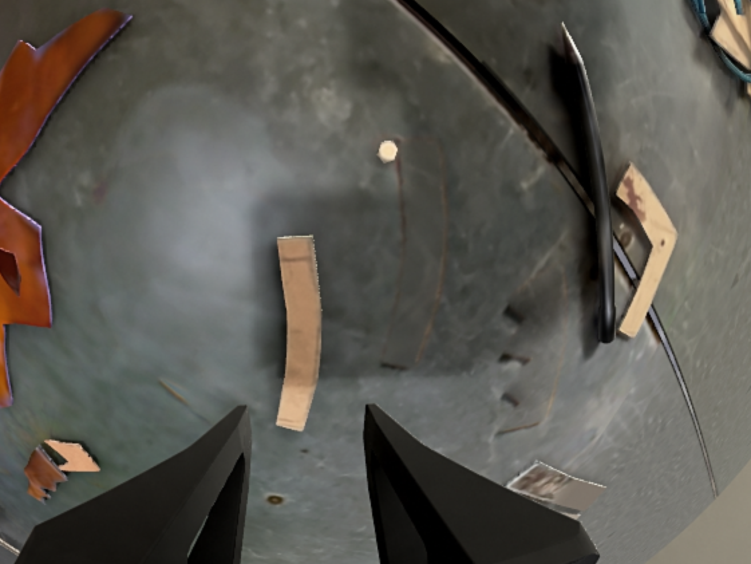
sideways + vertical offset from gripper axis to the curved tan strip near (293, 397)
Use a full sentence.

The gripper should go 0.6 cm to the left and 2.1 cm down.

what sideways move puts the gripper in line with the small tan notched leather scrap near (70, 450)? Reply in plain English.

13.4 cm to the left to line up with the small tan notched leather scrap near (70, 450).

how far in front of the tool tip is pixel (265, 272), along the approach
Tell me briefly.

It's 4.1 cm.

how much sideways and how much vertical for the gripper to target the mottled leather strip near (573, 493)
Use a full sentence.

The offset is 17.7 cm to the right and 13.3 cm down.

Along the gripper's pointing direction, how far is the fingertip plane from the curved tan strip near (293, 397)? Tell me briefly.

The curved tan strip near (293, 397): 3.8 cm.

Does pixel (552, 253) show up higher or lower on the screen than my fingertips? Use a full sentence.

In the picture, pixel (552, 253) appears higher than the fingertips.

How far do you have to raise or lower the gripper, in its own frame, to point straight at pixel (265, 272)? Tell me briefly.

Shift 3.3 cm up.

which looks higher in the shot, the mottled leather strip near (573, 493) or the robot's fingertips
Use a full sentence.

The robot's fingertips are higher in the shot.

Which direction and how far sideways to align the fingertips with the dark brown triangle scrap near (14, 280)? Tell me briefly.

It comes to 13.1 cm to the left.

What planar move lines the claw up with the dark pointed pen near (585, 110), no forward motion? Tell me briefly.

That's 10.5 cm to the right and 9.8 cm up.

